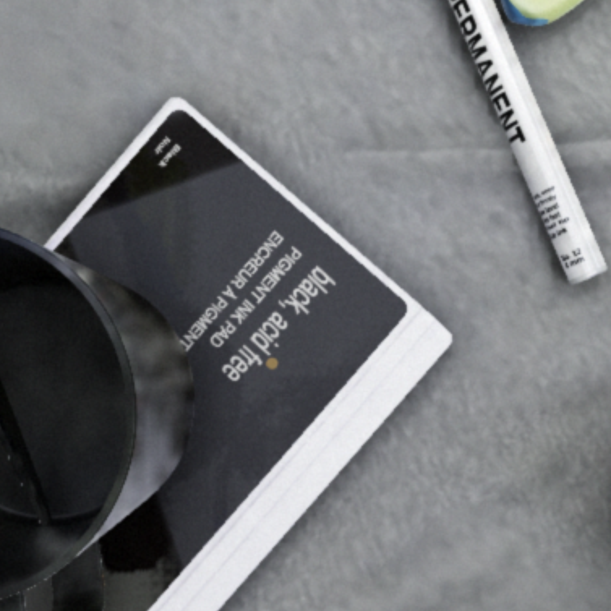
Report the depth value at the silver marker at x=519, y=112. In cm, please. 31.0 centimeters
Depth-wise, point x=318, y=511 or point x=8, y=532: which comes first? Point x=8, y=532
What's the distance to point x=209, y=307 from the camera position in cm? 30.6 centimeters
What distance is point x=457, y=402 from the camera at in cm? 31.9 centimeters
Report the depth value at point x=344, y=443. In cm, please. 30.5 centimeters
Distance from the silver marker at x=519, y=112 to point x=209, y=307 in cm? 11.9 centimeters
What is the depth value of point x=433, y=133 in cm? 31.9 centimeters
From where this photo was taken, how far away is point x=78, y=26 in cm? 33.2 centimeters
